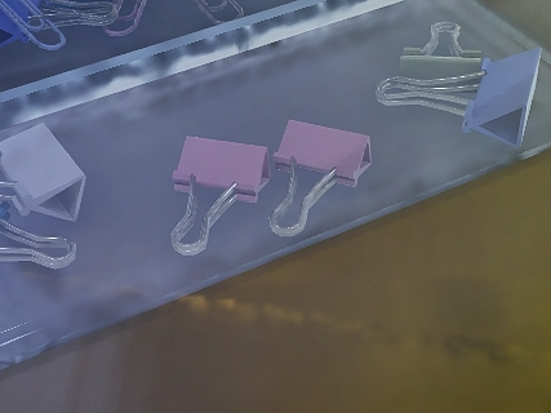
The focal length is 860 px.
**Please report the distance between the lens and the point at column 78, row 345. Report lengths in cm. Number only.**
13.1

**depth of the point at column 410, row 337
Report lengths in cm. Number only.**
12.8

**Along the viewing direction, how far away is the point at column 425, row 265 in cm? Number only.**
13.9

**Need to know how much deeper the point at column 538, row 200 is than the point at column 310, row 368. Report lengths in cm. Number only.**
2.4

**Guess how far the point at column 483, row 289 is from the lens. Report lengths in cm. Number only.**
13.4

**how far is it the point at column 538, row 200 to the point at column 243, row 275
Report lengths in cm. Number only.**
5.3

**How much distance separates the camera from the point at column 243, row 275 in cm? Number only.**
14.0

